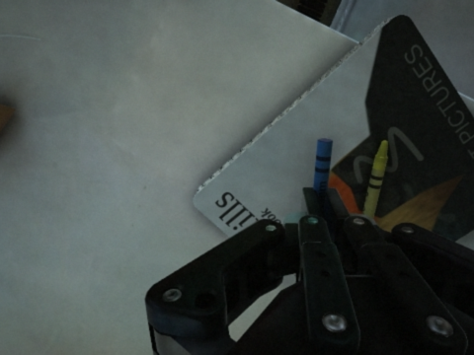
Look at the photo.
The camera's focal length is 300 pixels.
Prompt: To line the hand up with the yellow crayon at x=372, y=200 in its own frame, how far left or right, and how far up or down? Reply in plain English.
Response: Shift 1.7 in right and 0.5 in down.

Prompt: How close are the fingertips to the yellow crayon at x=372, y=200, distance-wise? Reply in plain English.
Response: Around 2.1 in, I'd say.

